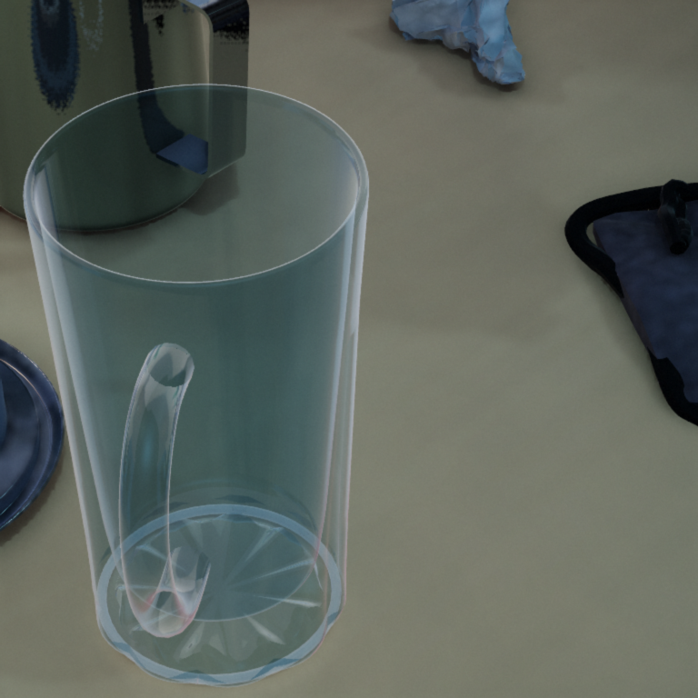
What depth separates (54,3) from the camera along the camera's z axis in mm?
603

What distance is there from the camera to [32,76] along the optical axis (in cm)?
61.9

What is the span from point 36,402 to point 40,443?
0.62 inches

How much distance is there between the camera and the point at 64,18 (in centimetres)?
60.6

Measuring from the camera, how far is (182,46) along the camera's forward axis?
2.067 ft

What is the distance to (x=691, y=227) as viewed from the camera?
634mm

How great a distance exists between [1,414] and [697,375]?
0.179 metres

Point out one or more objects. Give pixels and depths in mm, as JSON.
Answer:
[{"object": "clear glass mug", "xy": [190, 214], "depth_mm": 509}]

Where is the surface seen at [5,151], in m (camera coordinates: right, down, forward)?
(-0.095, -0.055, 0.640)

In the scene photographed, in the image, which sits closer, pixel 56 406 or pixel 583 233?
pixel 56 406

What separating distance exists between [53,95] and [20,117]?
1.4 centimetres

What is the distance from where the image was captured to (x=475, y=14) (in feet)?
2.324

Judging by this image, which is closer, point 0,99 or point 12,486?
point 12,486

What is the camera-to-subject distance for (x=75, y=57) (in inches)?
24.14

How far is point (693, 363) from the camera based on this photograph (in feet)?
1.970

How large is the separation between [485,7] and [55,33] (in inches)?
6.08

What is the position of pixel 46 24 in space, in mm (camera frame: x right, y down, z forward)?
(-79, -85, 608)

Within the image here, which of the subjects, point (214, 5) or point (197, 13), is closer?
point (214, 5)
